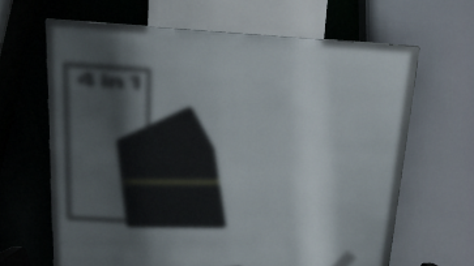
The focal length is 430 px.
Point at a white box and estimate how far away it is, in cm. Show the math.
Position in the image: (233, 188)
Edges: (51, 177), (400, 185)
Apparent size = sqrt((400 - 51)^2 + (185 - 177)^2) = 349 px
Actual size ≈ 9.4 cm
Depth = focal length * actual size / apparent size = 430 * 9.4 / 349 = 11.6 cm
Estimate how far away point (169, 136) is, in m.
0.112
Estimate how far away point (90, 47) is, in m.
0.107
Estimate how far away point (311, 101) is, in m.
0.112
